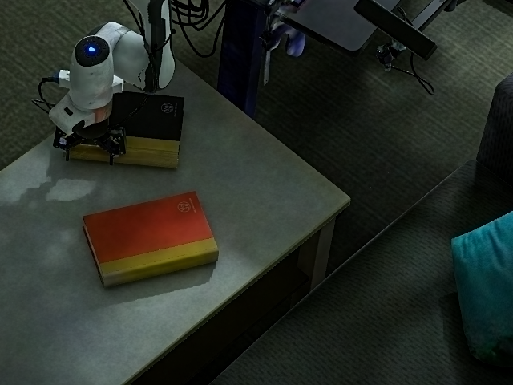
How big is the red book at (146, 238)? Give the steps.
True span ≈ 24.8 cm
Opposite edges: (91, 252), (208, 224)
Span in the image = √((208 − 91)² + (252 − 224)²) = 120 px
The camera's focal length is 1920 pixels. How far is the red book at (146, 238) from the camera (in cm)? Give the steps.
Depth = focal length × true span / span in the image = 1920 × 24.8 / 120 = 396.8 cm
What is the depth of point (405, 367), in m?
3.833
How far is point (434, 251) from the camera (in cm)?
399.3
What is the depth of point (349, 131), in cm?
473.4
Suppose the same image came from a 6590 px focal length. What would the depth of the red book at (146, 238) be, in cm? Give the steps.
Depth = focal length × true span / span in the image = 6590 × 24.8 / 120 = 1361.9 cm
